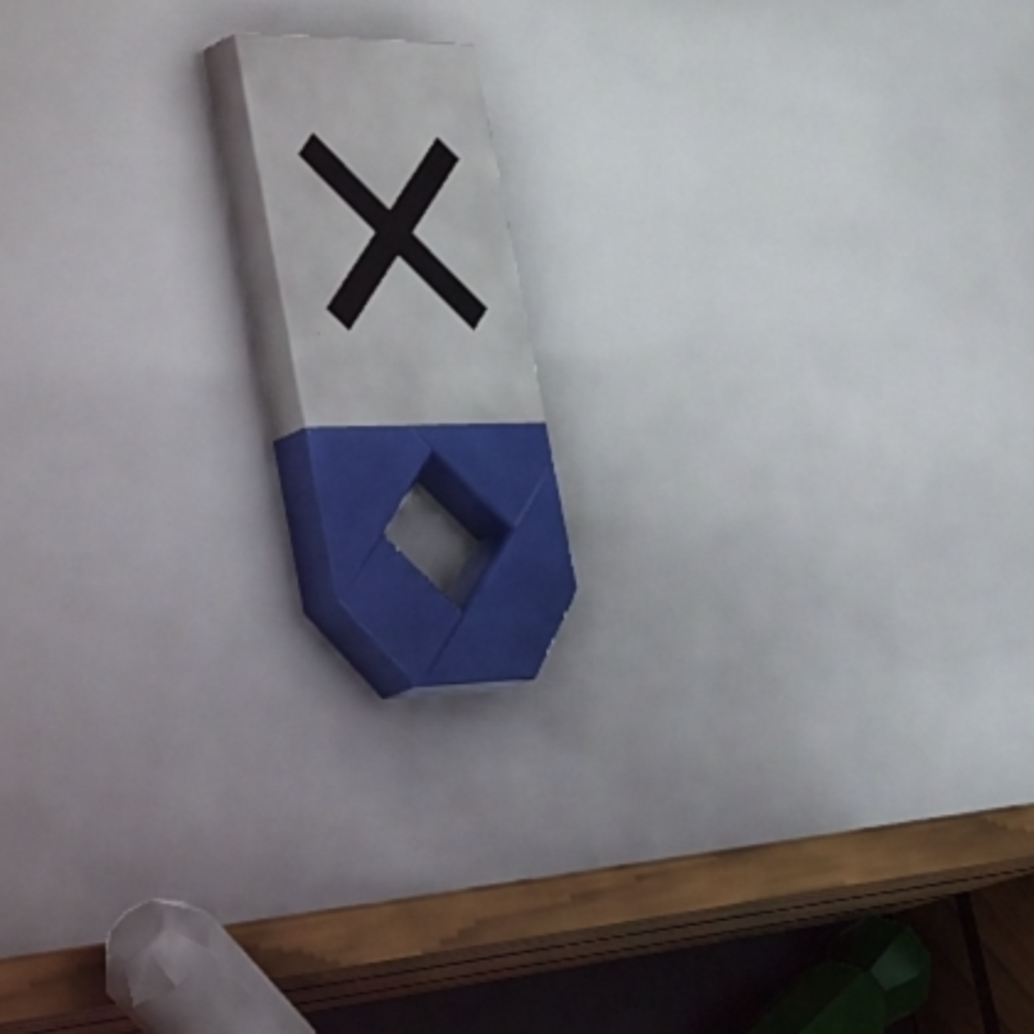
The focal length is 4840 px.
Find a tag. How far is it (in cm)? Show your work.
Location: (404, 289)
Edges: (339, 37), (457, 693)
Size in the image = √((457 - 339)² + (693 - 37)²) = 667 px
True size ≈ 5.3 cm
Depth = focal length · true size / size in the image = 4840 · 5.3 / 667 = 38.5 cm
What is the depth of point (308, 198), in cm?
37.2
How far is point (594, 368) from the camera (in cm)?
39.4
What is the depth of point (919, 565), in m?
0.414
